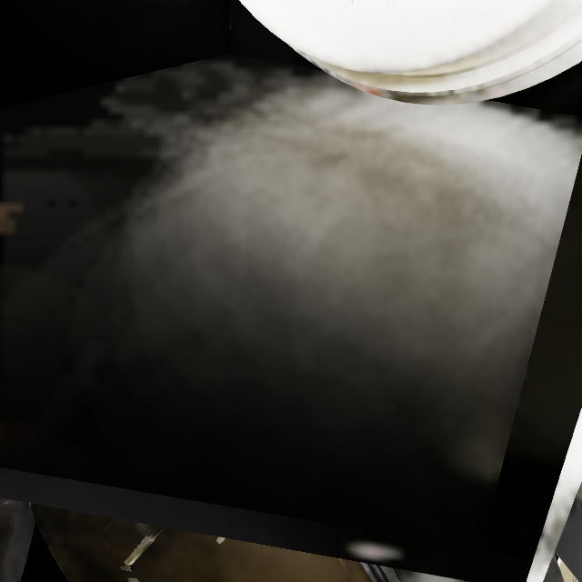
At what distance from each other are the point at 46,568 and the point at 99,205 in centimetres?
10.7

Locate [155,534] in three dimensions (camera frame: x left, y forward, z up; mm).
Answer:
(18, 90, -33)

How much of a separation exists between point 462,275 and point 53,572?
0.127 metres

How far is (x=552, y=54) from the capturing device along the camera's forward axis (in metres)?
0.094

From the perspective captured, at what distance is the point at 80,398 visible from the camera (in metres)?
0.050

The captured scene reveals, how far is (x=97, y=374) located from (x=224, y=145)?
57mm

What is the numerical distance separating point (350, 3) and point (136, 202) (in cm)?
4.3

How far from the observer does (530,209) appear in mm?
85

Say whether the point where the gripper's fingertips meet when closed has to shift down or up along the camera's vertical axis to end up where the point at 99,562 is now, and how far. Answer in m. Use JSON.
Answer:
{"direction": "down", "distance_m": 0.017}

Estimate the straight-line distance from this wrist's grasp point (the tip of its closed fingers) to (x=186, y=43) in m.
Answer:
0.088

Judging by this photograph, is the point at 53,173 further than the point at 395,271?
Yes

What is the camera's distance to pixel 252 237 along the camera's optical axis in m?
0.075

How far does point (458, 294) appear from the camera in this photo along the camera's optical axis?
66mm

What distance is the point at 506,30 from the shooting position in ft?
0.280

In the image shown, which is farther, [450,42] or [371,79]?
[371,79]

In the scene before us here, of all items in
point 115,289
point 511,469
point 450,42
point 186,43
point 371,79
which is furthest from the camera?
point 186,43

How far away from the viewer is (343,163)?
0.097 m

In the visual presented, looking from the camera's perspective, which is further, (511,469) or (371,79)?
(371,79)

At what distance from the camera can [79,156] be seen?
96 mm

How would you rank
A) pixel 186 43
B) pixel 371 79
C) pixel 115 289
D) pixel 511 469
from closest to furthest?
pixel 511 469 < pixel 115 289 < pixel 371 79 < pixel 186 43

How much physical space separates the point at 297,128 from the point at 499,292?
0.056 meters

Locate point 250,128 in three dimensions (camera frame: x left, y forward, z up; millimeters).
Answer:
(7, 110, 27)

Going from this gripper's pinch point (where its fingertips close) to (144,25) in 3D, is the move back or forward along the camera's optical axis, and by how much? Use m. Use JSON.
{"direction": "forward", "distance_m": 0.020}

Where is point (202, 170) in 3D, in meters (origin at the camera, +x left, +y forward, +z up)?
(0.012, 0.093, 0.017)

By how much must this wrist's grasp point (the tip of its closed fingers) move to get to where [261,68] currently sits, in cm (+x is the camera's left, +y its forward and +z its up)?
(0.2, 3.2, 7.5)

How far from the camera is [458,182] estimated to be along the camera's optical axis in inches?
3.63
